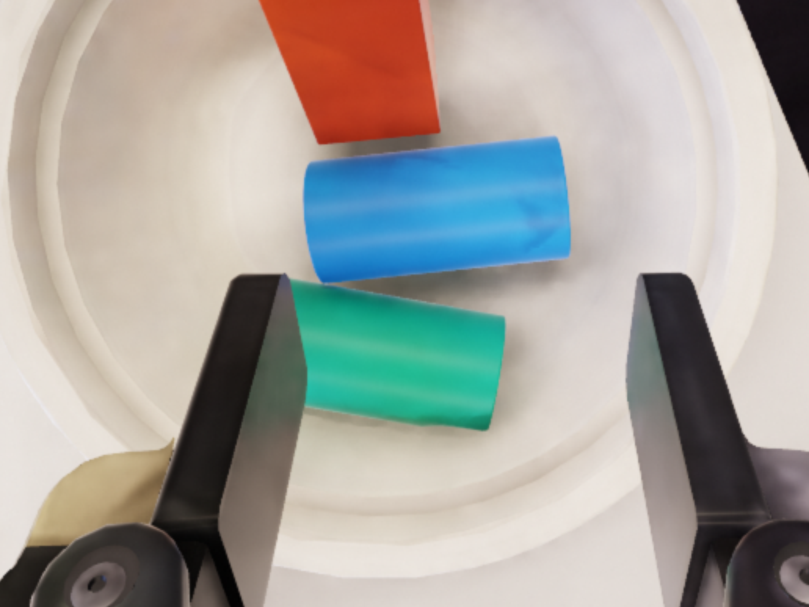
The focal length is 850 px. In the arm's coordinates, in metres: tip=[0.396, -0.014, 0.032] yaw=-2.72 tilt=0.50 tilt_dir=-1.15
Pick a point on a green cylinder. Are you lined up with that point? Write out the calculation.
Green cylinder: at (449, 372)
Where the gripper would land: (469, 229)
Error right in the picture ≈ -0.004 m
Error up in the picture ≈ -0.032 m
Picture right, in the arm's axes = (cos(yaw), sin(yaw)) = (cos(-2.72), sin(-2.72)) = (-0.912, -0.409)
Picture up, in the arm's axes = (-sin(yaw), cos(yaw)) = (0.409, -0.912)
Move = error right × picture right + error up × picture up = -0.004 × (-0.912, -0.409) + (-0.032) × (0.409, -0.912) = (-0.009, 0.031) m
Target = tip + move = (0.396, -0.014) + (-0.009, 0.031) = (0.387, 0.017) m
Length of the move = √((-0.009)² + 0.031²) = 0.032 m
Lined up (within 0.02 m)? 0.032 ≥ 0.02, so no
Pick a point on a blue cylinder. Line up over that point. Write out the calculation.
Blue cylinder: at (347, 215)
Where the gripper would land: (469, 229)
Error right in the picture ≈ -0.027 m
Error up in the picture ≈ 0.003 m
Picture right, in the arm's axes = (cos(yaw), sin(yaw)) = (cos(-2.72), sin(-2.72)) = (-0.912, -0.409)
Picture up, in the arm's axes = (-sin(yaw), cos(yaw)) = (0.409, -0.912)
Move = error right × picture right + error up × picture up = -0.027 × (-0.912, -0.409) + 0.003 × (0.409, -0.912) = (0.026, 0.008) m
Target = tip + move = (0.396, -0.014) + (0.026, 0.008) = (0.422, -0.006) m
Length of the move = √(0.026² + 0.008²) = 0.027 m
Lined up before moving (within 0.02 m)? 0.027 ≥ 0.02, so no
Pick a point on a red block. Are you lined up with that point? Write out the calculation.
Red block: at (370, 3)
Where the gripper would land: (469, 229)
Error right in the picture ≈ -0.018 m
Error up in the picture ≈ 0.046 m
Picture right, in the arm's axes = (cos(yaw), sin(yaw)) = (cos(-2.72), sin(-2.72)) = (-0.912, -0.409)
Picture up, in the arm's axes = (-sin(yaw), cos(yaw)) = (0.409, -0.912)
Move = error right × picture right + error up × picture up = -0.018 × (-0.912, -0.409) + 0.046 × (0.409, -0.912) = (0.035, -0.035) m
Target = tip + move = (0.396, -0.014) + (0.035, -0.035) = (0.431, -0.049) m
Length of the move = √(0.035² + (-0.035)²) = 0.049 m
Lined up (within 0.02 m)? 0.049 ≥ 0.02, so no
